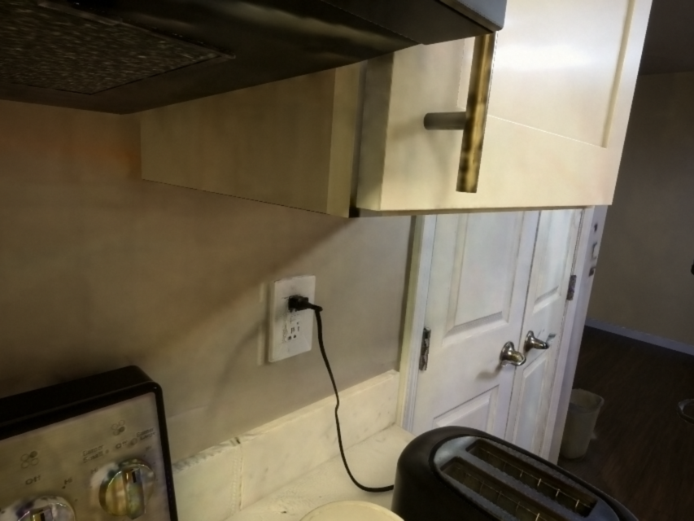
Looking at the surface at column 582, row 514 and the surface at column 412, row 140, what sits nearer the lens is the surface at column 412, row 140.
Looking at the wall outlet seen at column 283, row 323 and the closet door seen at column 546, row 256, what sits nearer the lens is the wall outlet.
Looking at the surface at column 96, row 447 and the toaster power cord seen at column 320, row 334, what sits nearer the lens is the surface at column 96, row 447.
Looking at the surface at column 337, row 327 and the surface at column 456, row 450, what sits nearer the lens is the surface at column 456, row 450.
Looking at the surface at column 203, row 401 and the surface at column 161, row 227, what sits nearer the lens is the surface at column 161, row 227.
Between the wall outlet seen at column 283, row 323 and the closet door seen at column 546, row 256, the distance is 952 millimetres.
